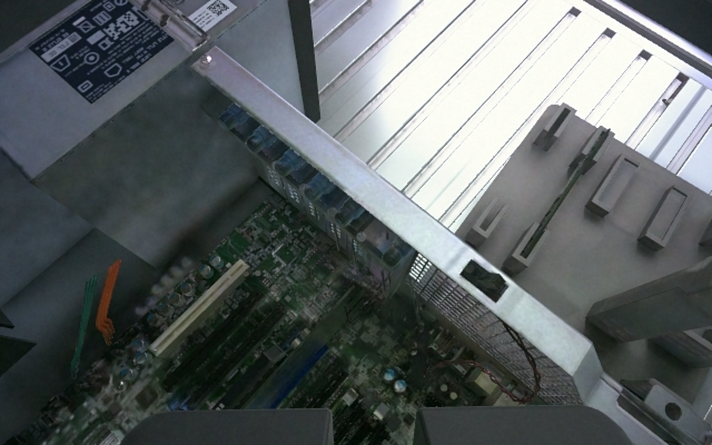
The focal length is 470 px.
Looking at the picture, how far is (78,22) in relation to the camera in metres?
0.244

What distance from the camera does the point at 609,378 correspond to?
20.3 cm

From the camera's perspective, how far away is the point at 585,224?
1.271ft

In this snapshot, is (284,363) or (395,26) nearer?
(284,363)

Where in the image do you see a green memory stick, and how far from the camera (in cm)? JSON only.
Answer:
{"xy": [575, 177], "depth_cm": 37.1}

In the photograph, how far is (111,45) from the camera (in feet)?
0.785

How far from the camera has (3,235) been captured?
30.6 cm

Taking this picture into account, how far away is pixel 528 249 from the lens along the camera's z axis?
1.135ft

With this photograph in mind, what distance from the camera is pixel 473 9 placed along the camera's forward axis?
48.6 cm

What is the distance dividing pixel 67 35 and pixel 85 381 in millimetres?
215

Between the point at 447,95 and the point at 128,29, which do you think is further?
the point at 447,95

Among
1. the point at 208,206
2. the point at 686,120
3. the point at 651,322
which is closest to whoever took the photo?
the point at 651,322

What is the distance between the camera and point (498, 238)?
0.382 metres

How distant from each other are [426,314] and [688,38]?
160.9cm

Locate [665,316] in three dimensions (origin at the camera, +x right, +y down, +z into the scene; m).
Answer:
(0.189, 0.057, 0.288)

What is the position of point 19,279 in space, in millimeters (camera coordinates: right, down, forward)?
(-245, 42, 345)

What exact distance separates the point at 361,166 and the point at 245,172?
17.1 centimetres

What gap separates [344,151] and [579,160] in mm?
257
